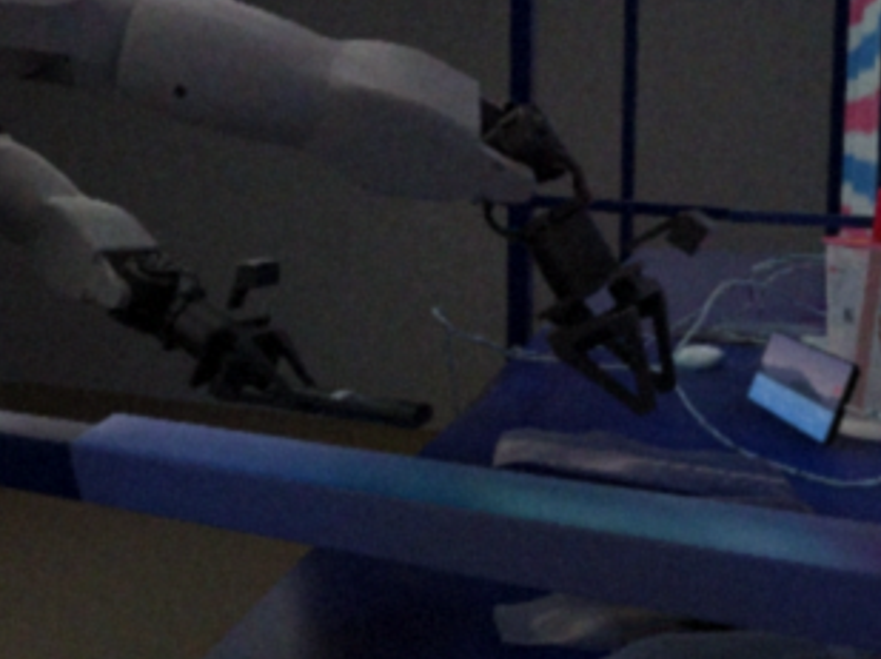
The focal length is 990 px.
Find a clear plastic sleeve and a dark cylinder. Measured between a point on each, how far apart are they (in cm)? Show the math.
Clear plastic sleeve: at (640, 460), depth ≈ 75.8 cm
Dark cylinder: at (406, 417), depth ≈ 89.4 cm
Gap in the image plane ≈ 17.0 cm
Depth gap = 89.4 - 75.8 = 13.6 cm
Straight-line distance = √(gap in the image plane² + depth gap²) = √(17.0² + 13.6²) = 21.8 cm
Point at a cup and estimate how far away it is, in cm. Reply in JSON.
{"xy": [871, 329], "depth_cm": 85.3}
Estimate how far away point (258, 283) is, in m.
0.965
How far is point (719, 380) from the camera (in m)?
1.084
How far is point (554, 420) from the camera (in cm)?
93.2
